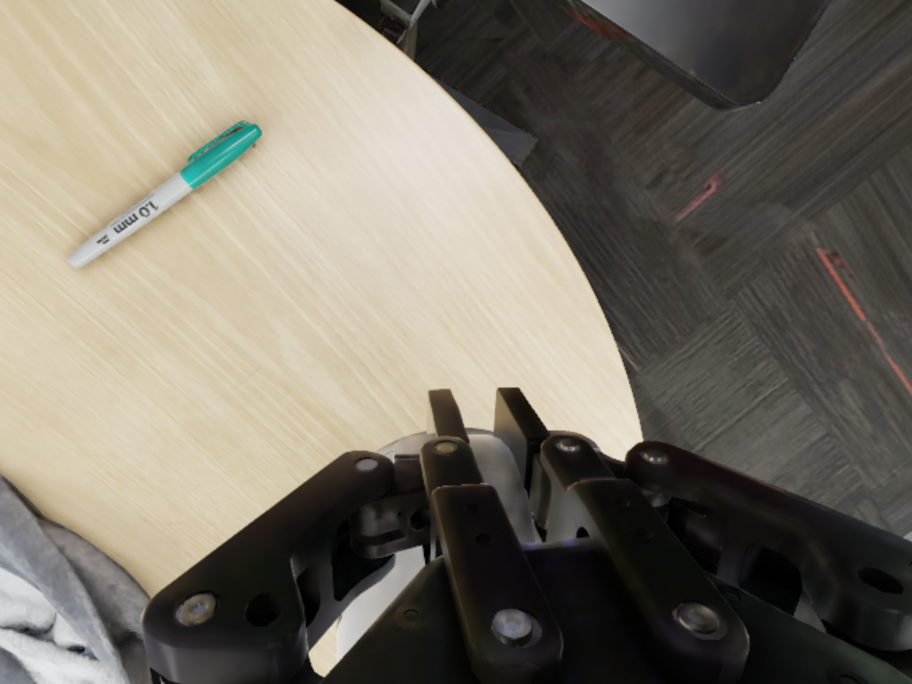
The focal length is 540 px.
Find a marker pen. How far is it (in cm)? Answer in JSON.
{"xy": [171, 196], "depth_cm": 30.8}
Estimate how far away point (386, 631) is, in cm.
8.0
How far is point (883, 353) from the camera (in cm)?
117.6
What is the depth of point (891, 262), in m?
1.125
